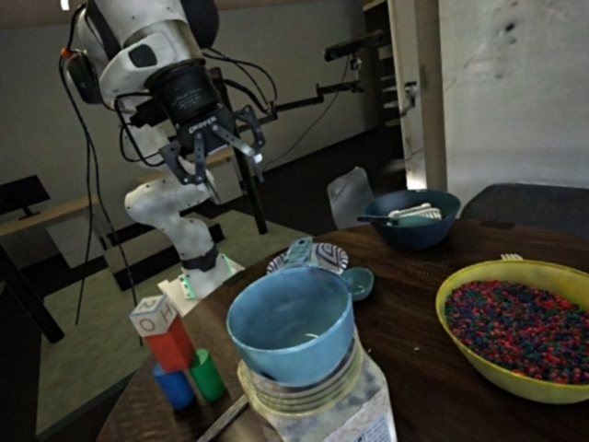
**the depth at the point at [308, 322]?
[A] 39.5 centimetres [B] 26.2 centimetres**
B

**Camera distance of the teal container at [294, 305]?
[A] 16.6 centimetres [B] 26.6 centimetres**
B

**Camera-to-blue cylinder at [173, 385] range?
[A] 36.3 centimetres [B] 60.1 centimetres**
A

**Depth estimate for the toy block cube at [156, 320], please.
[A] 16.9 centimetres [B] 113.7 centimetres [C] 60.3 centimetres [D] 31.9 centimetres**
D

